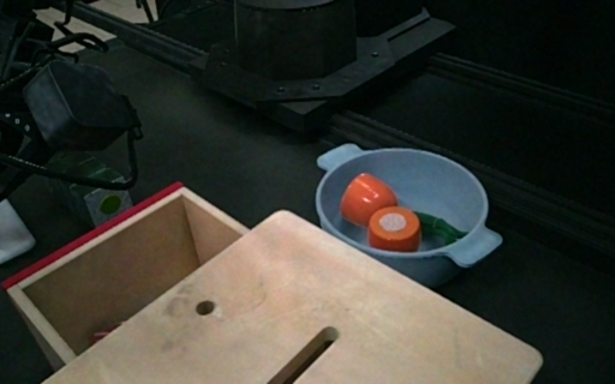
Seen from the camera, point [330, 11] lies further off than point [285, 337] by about 0.299 meters.
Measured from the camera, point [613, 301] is 0.372 meters away.
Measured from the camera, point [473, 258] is 0.342 meters away.
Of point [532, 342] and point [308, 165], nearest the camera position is point [532, 342].
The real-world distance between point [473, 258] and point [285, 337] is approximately 0.160 meters.
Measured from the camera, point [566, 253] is 0.410 meters away.
